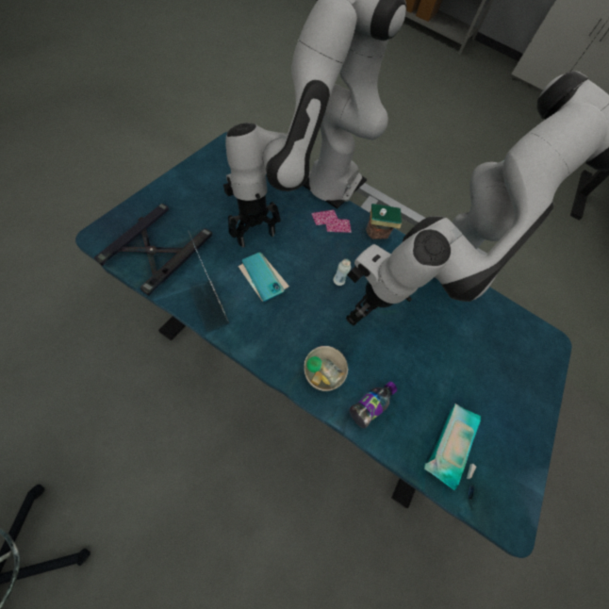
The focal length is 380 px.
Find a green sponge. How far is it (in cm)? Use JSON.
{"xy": [392, 221], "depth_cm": 126.7}
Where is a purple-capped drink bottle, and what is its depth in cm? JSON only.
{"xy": [373, 403], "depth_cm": 96.5}
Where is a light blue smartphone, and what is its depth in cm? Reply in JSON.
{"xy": [258, 266], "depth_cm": 117.1}
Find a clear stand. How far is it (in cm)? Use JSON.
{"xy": [210, 304], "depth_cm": 107.9}
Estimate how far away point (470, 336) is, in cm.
120.4
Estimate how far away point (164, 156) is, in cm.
230.1
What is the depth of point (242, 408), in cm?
160.9
